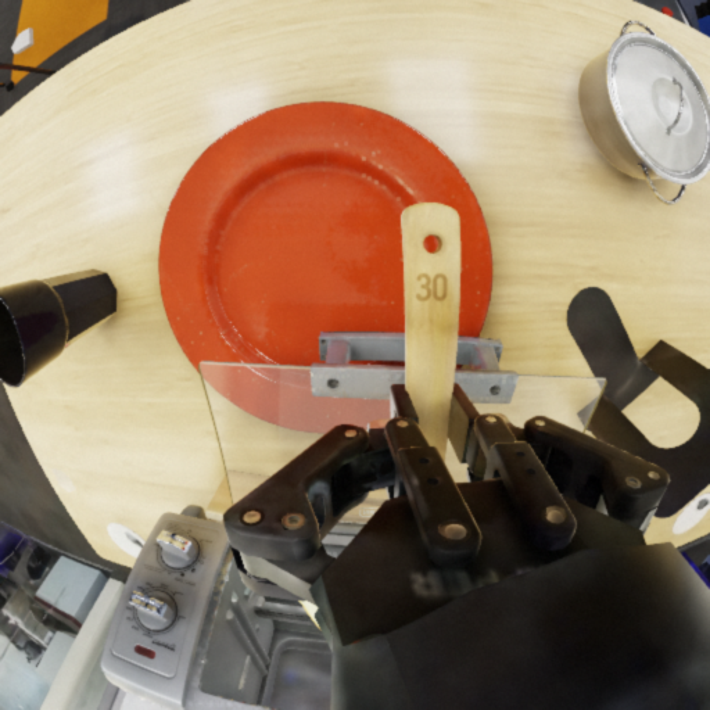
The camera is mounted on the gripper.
Input: Quick one: depth of pixel (519, 82)?
Output: Approx. 19.7 cm.
Input: Give me the range from the camera to pixel (365, 70).
Output: Approx. 20.5 cm.
Input: If I drew a straight line from the black cup seen at (70, 305) to the steel pot lid seen at (670, 101), how long would it be?
Output: Approx. 49.3 cm.
